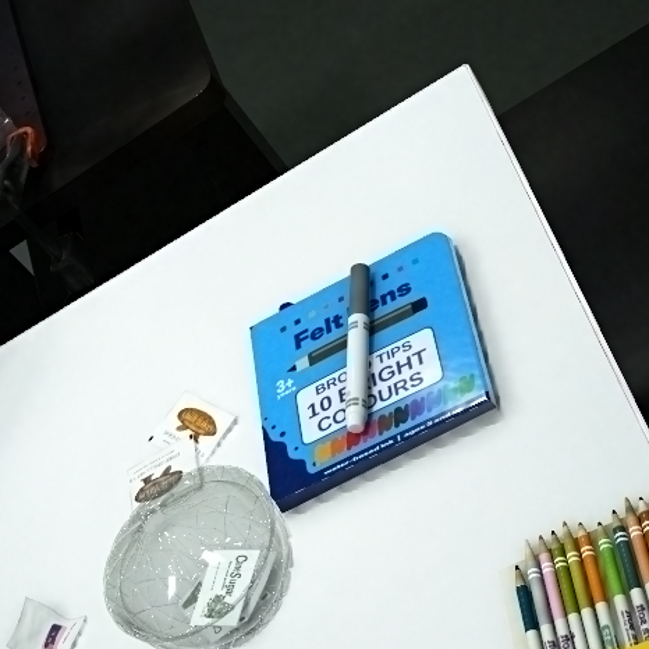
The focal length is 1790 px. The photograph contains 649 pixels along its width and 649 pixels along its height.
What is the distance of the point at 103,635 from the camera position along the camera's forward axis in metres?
1.180

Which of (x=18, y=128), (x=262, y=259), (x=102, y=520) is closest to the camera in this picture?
(x=102, y=520)

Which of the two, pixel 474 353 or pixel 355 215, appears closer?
pixel 474 353

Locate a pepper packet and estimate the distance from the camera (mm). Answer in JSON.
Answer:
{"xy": [215, 424], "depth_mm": 1244}

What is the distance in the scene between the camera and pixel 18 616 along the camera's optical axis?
1233mm

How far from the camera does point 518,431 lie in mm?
1105

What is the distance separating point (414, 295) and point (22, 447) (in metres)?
0.339

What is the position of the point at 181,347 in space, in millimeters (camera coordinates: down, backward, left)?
(17, -1317, 105)

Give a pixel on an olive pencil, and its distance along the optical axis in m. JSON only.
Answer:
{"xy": [559, 563], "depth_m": 1.019}

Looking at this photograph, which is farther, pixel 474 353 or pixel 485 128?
pixel 485 128

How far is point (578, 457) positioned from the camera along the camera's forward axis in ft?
3.507

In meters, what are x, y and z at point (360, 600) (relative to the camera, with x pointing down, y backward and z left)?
(0.168, -1.088, -0.022)

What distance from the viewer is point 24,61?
1.639m

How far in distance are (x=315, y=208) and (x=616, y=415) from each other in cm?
34.9

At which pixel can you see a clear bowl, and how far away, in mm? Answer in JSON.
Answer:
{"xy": [275, 581], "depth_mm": 1079}

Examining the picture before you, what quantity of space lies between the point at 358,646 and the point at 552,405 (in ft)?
0.623

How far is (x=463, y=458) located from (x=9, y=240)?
57.3cm

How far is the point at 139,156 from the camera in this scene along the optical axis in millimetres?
1516

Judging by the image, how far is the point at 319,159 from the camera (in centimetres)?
136.8

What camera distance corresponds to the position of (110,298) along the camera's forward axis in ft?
4.581
